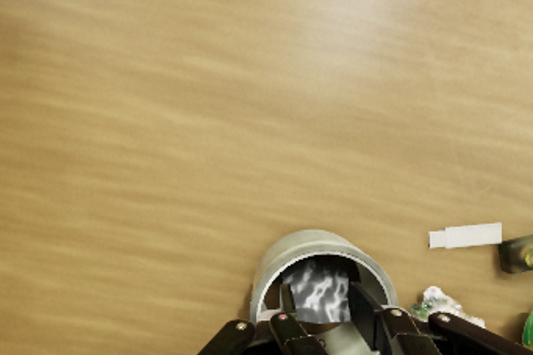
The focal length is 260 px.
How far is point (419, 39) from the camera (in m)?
0.18
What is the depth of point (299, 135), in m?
0.19
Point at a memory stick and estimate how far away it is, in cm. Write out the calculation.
Pixel: (491, 236)
Opposite edges: (428, 239), (501, 232)
Size in pixels = sqrt((501 - 428)^2 + (239 - 232)^2) = 73 px
Actual size: about 5.6 cm
Distance from the camera = focal length * actual size / size in pixels = 260 * 5.6 / 73 = 19.9 cm
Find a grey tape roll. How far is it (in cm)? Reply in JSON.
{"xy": [289, 251], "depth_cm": 14.8}
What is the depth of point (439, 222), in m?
0.20
